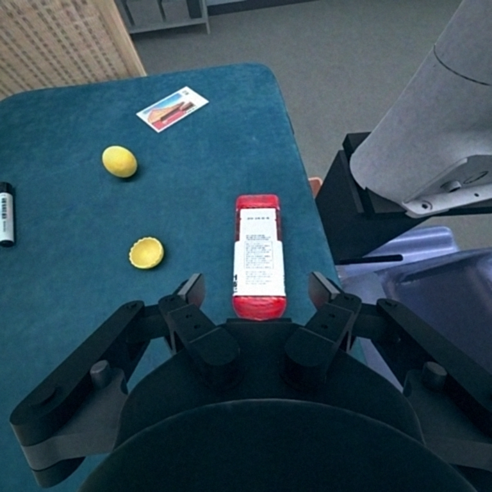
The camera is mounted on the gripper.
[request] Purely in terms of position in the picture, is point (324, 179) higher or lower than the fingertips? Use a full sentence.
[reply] In the picture, point (324, 179) appears higher than the fingertips.
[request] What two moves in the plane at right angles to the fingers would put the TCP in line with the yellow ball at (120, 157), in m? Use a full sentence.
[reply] Lining the jaws up with the yellow ball at (120, 157) requires a translation of 0.228m left and 0.140m up.
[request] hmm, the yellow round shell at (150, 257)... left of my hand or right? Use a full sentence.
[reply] The side of the gripper that the yellow round shell at (150, 257) is on is the left.
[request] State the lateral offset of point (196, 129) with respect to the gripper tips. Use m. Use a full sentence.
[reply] I need to move sideways to line up with point (196, 129), and the move is 0.124m left.
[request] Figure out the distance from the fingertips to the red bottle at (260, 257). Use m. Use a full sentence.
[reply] Measured from the fingertips, the red bottle at (260, 257) is 0.057m away.
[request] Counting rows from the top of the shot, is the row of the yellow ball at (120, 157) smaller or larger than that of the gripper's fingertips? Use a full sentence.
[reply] The row number is smaller for the yellow ball at (120, 157).
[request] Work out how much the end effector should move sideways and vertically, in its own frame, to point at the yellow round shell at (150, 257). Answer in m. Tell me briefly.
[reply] Shift 0.160m left and 0.018m down.
